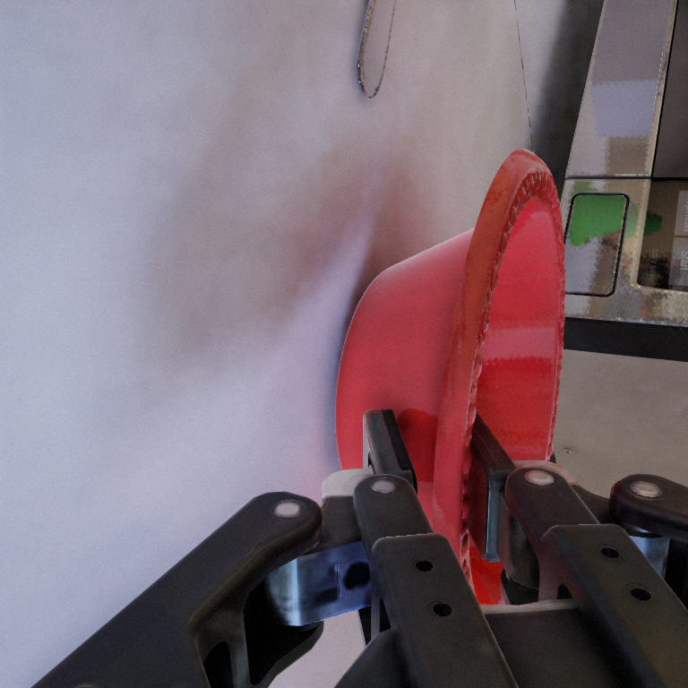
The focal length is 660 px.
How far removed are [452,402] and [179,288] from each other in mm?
60

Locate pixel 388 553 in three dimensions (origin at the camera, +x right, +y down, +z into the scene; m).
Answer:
(0.007, 0.031, 0.097)

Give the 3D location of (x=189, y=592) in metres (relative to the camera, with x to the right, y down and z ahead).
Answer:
(-0.022, 0.036, 0.095)

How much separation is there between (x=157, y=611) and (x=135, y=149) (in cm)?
7.5

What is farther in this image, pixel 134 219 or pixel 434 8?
pixel 434 8

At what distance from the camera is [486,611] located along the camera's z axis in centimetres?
9.5

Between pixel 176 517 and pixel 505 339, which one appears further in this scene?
pixel 505 339

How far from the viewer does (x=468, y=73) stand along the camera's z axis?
277mm

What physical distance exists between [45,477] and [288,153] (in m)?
0.092

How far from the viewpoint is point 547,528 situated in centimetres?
10.9

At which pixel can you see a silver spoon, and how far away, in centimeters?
(376, 33), 18.8 centimeters

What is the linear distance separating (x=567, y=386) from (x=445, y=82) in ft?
0.629

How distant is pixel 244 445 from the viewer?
155mm

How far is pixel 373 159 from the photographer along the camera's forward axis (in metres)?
0.202

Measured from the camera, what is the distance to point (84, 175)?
0.105 meters

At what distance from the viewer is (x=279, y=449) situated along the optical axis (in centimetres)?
17.0

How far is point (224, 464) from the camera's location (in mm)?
149

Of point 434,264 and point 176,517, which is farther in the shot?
point 434,264
